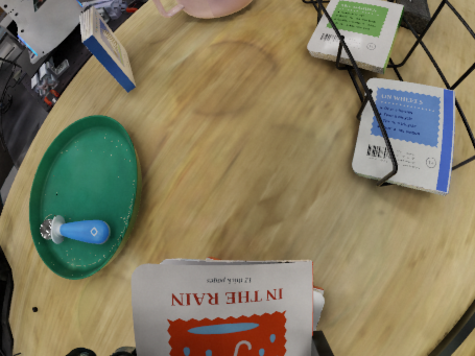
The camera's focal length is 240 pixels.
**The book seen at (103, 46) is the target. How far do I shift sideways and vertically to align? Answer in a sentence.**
The lateral and vertical move bringing the gripper in line with the book seen at (103, 46) is 151 mm to the left and 242 mm up.

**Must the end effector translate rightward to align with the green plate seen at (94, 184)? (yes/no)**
No.

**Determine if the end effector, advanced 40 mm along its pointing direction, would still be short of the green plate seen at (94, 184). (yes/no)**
Yes.

